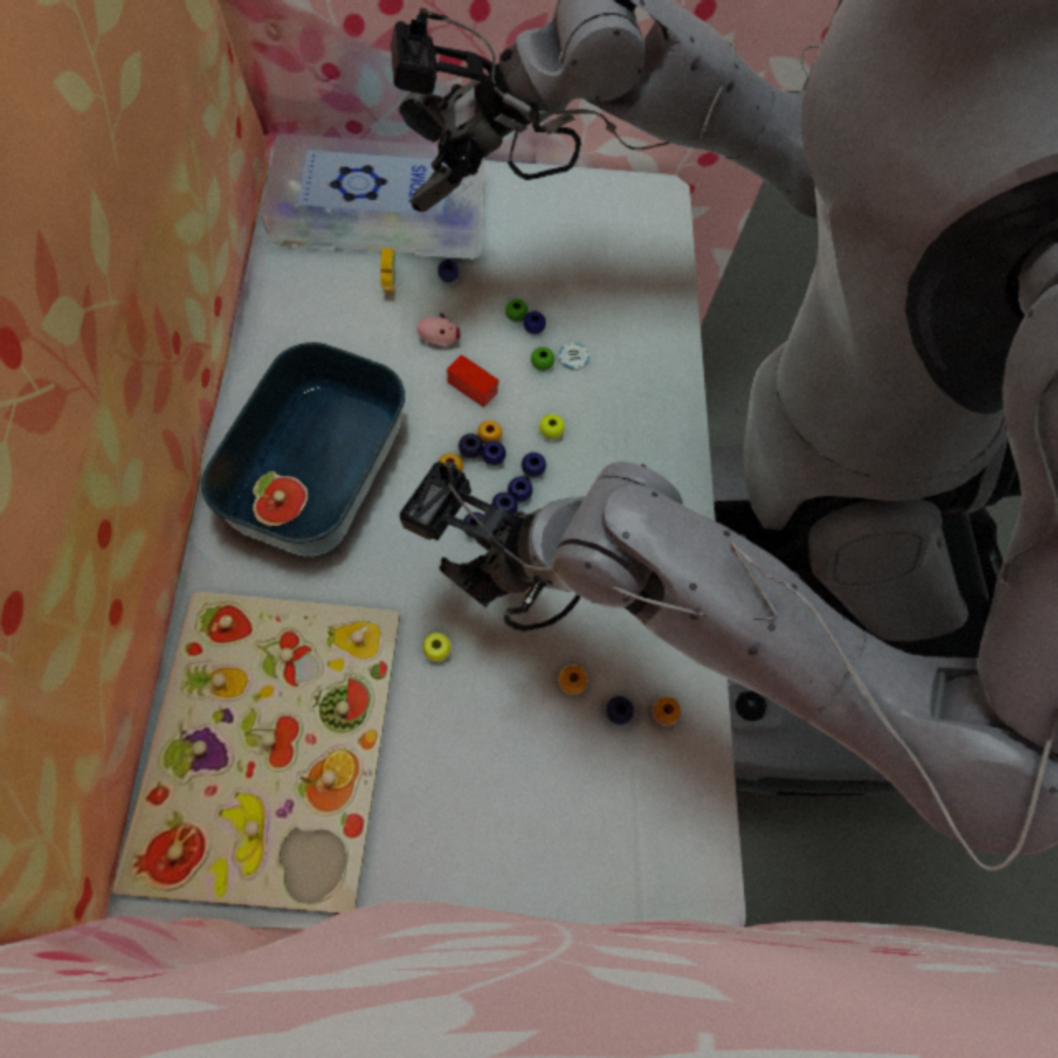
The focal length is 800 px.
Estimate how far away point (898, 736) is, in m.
0.549
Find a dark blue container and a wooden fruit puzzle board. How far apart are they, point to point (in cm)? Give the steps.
Dark blue container: pixel (324, 422), depth ≈ 97.8 cm
Wooden fruit puzzle board: pixel (305, 862), depth ≈ 77.3 cm
Offset across the image ≈ 45.2 cm
Depth offset = 97.8 − 77.3 = 20.5 cm
Distance = √(offset across the image² + depth offset²) = √(45.2² + 20.5²) = 49.6 cm
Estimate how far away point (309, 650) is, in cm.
85.4
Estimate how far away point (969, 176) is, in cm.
45.2
